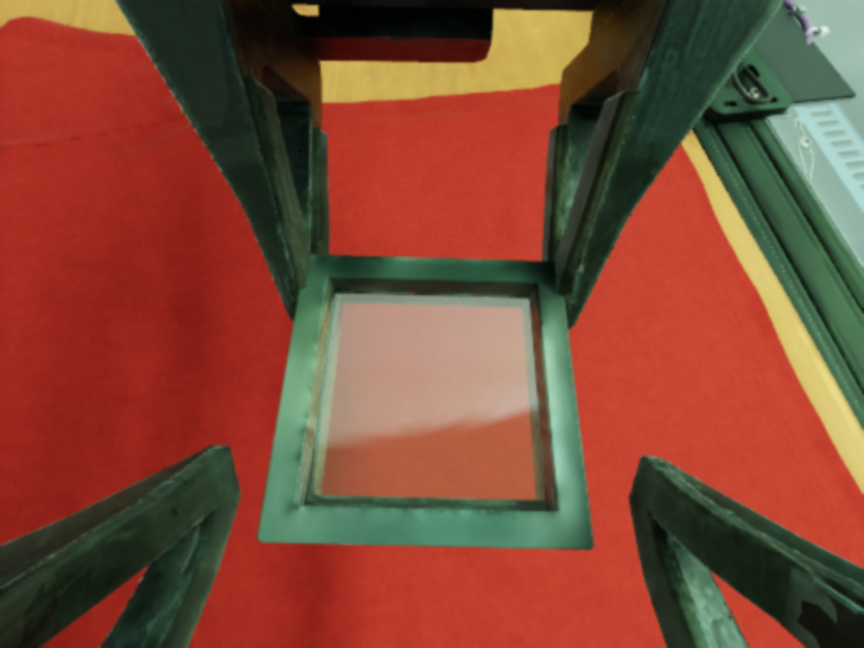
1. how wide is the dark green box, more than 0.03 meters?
yep
